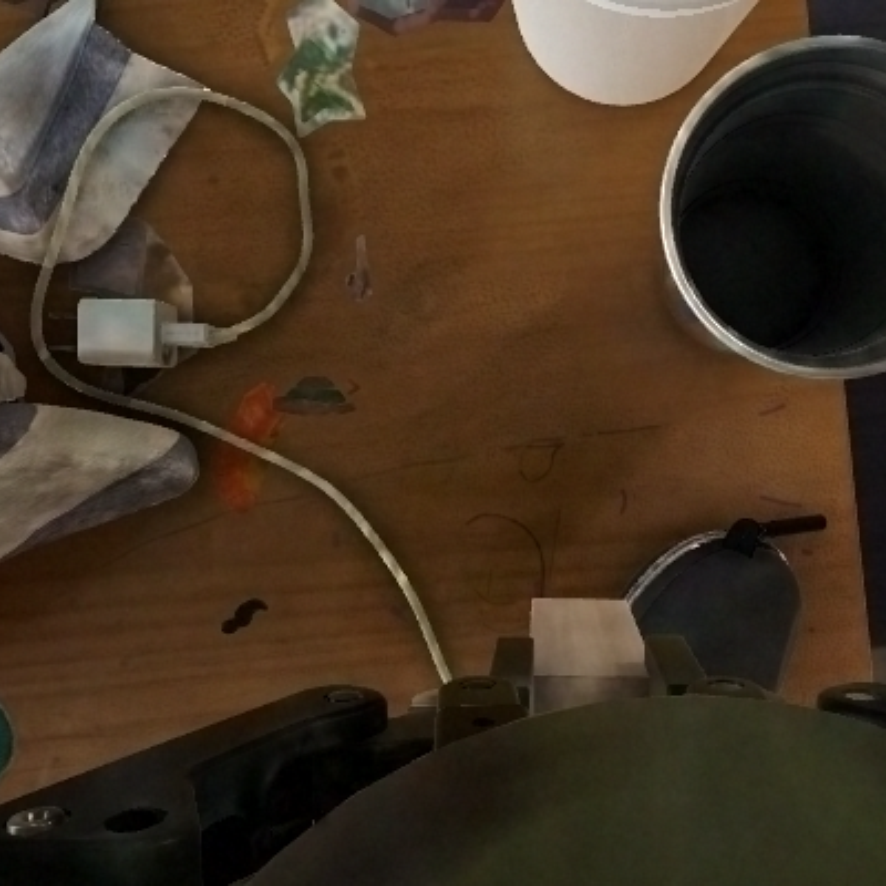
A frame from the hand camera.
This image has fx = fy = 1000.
For pointing straight at the white cable at x=311, y=477, is the needed shift up or down in the camera frame?

Up

Does the white cable at x=311, y=477 appear on the left or right relative to the tool tip?

Left

If you want to line up with the white charger at x=120, y=320, is it a left or a right move?

Left

